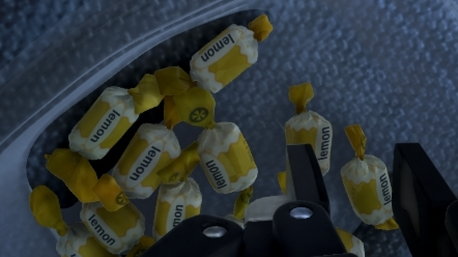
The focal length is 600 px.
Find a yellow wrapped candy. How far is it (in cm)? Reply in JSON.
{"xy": [372, 198], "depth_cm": 21.7}
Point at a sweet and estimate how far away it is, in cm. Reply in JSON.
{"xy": [98, 119], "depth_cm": 19.6}
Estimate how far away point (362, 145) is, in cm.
21.8
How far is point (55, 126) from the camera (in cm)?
20.3
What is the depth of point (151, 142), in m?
0.200
